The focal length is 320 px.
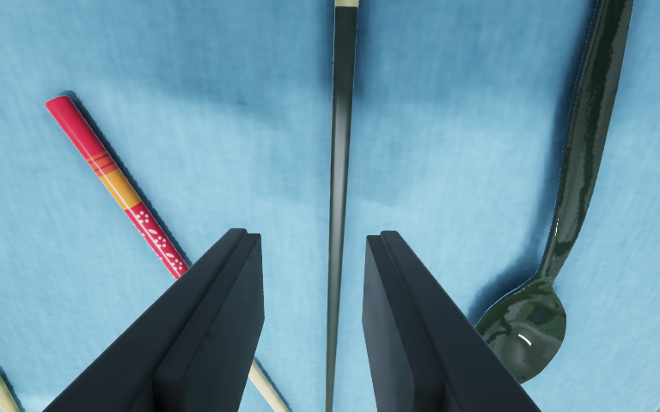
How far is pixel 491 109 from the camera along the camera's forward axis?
95 mm

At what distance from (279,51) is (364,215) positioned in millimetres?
56

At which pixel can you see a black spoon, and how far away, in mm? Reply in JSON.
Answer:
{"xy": [518, 345], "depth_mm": 132}

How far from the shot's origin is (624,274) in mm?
122

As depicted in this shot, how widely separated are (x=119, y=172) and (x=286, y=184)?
0.051 m

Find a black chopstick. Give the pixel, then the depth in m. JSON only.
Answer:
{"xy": [341, 51], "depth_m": 0.083}

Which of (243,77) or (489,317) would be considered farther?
(489,317)

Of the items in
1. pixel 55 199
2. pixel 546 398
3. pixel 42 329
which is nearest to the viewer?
pixel 55 199

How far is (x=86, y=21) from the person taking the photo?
85 mm

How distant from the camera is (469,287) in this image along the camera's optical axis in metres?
0.124

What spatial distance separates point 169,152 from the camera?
10.0cm

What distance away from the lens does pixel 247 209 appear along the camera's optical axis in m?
0.109

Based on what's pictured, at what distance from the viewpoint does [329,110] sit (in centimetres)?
9.5

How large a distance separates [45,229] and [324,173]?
0.098 m

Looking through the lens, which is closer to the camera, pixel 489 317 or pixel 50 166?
pixel 50 166

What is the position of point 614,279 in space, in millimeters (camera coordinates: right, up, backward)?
(108, -28, -123)

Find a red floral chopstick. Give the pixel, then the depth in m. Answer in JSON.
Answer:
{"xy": [58, 111], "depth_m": 0.088}

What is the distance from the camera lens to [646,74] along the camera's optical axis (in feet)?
0.299

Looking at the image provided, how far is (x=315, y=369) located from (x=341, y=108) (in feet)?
0.371

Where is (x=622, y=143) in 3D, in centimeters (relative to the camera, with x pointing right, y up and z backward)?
(9.0, 1.9, -10.0)
